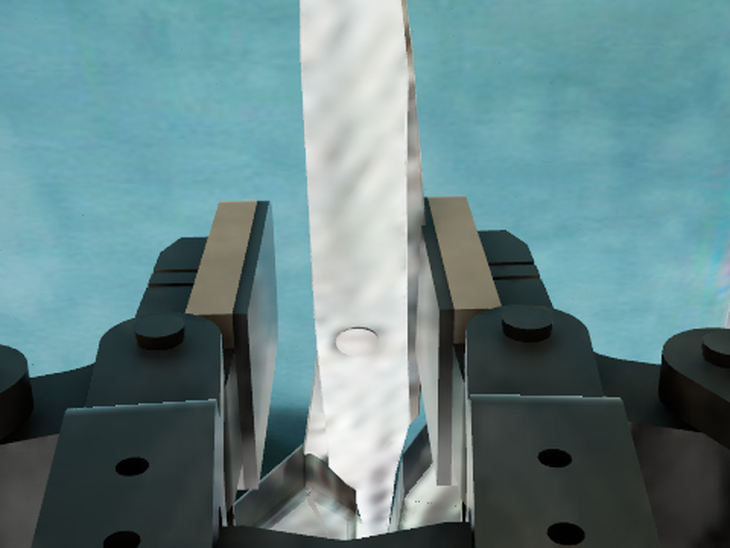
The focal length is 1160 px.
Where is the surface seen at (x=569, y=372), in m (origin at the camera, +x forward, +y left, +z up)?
(0.107, -0.019, -0.009)

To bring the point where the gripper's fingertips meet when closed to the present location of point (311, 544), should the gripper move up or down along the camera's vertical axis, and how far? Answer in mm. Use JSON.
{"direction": "down", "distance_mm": 19}

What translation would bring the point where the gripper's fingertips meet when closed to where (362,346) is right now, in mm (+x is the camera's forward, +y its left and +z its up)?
(1, -2, -8)

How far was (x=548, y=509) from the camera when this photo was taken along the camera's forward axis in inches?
3.15

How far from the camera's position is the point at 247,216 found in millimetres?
147

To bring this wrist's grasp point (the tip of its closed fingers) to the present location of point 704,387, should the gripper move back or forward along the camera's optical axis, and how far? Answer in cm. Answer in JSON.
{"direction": "back", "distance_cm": 4.9}

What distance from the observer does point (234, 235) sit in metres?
0.141

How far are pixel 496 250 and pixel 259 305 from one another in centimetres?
3.1

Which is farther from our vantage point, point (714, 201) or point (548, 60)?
point (714, 201)

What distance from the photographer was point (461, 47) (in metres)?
0.253

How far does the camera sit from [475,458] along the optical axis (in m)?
0.086

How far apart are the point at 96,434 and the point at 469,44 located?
0.180 metres

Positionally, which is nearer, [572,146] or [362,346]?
[362,346]

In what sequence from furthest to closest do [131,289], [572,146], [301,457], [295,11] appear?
[131,289] > [572,146] > [295,11] > [301,457]

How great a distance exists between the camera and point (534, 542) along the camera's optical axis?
77 mm

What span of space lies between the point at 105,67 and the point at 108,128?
1.7 cm

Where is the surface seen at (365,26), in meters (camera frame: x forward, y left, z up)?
(0.119, 0.000, 0.025)

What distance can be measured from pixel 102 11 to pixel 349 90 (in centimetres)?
13.5

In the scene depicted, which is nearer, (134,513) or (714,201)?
(134,513)

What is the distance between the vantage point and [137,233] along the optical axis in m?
0.287

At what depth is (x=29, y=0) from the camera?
0.792ft

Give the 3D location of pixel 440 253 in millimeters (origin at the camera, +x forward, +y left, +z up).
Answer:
(135, -9, 2)

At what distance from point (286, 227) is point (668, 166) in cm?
9.3

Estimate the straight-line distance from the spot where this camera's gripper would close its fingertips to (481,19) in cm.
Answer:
11.4

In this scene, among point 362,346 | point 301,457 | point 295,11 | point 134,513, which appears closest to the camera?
point 134,513

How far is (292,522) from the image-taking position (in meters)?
0.177
